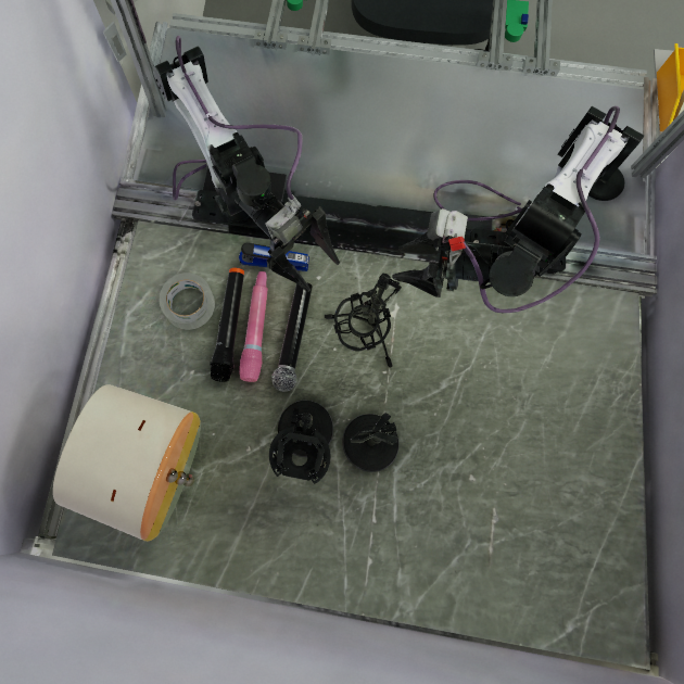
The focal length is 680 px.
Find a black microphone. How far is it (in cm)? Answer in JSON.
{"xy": [280, 377], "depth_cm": 136.8}
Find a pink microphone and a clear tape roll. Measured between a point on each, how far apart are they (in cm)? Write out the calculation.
Pink microphone: at (247, 370), depth ≈ 138.2 cm
Clear tape roll: at (207, 296), depth ≈ 143.1 cm
Difference in the image plane ≈ 16.8 cm
Depth difference = 143.1 - 138.2 = 4.9 cm
Straight-line distance = √(difference in the image plane² + depth difference²) = √(16.8² + 4.9²) = 17.5 cm
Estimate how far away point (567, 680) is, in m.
1.101
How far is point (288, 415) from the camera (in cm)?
137.3
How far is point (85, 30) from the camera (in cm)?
132.9
